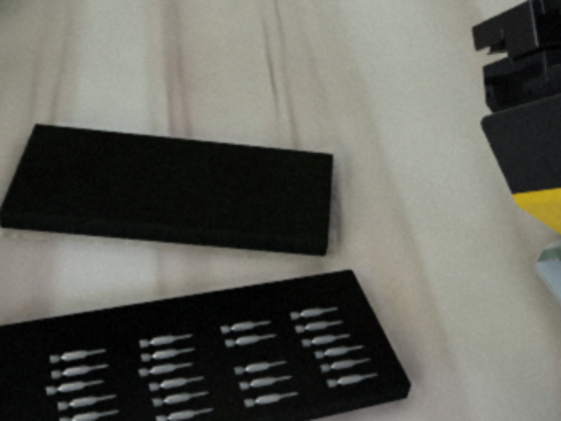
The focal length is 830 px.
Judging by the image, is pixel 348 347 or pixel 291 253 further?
pixel 291 253

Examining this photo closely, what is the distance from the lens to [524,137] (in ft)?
1.041

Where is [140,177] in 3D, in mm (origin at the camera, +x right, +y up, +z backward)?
(-64, 15, -379)

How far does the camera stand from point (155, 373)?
301 millimetres

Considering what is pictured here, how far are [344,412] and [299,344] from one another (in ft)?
0.102

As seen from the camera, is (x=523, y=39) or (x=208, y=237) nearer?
(x=523, y=39)

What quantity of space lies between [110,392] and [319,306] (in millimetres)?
90

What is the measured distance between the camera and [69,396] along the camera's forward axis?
0.954 feet

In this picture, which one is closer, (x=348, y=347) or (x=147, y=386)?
(x=147, y=386)

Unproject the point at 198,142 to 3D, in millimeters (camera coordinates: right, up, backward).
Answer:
(-40, 33, -403)

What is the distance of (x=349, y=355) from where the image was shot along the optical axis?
1.042 ft

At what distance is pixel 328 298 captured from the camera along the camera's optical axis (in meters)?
0.339

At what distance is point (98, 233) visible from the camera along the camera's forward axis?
360mm

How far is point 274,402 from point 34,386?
0.085 metres

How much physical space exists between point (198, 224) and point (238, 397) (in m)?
0.090

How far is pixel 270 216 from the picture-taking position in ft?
1.213

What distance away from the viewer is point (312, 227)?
367mm
